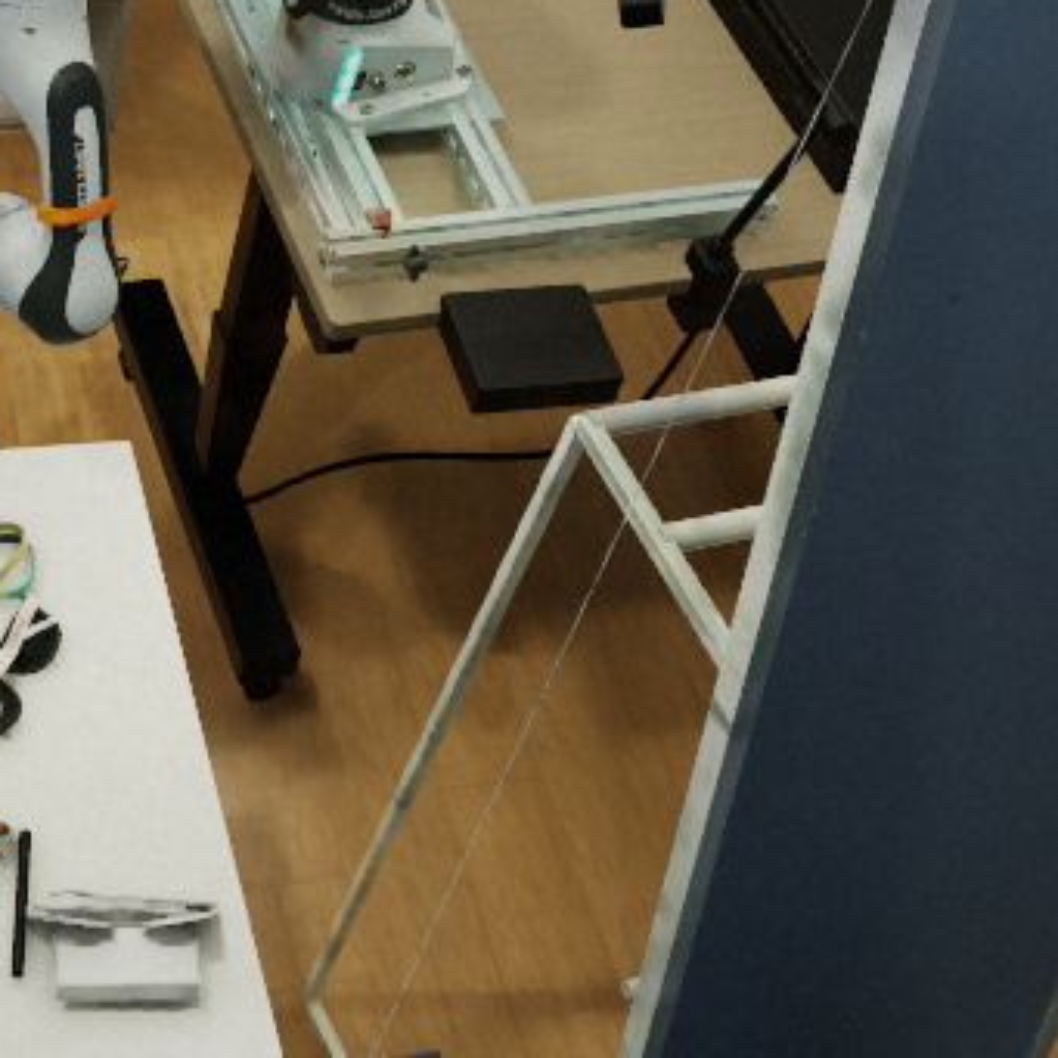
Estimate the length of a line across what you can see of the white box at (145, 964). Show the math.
True span ≈ 11.0 cm
Edges: (53, 964), (197, 964)
Span in pixels = 197 - 53 = 144 px
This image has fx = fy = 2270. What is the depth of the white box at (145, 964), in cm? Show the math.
Distance from the camera = focal length * true span / span in pixels = 2270 * 11.0 / 144 = 173.4 cm
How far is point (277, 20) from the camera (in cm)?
235.3
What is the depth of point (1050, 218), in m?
1.493
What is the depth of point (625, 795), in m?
2.824
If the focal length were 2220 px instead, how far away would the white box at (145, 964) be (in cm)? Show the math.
Distance from the camera = focal length * true span / span in pixels = 2220 * 11.0 / 144 = 169.6 cm
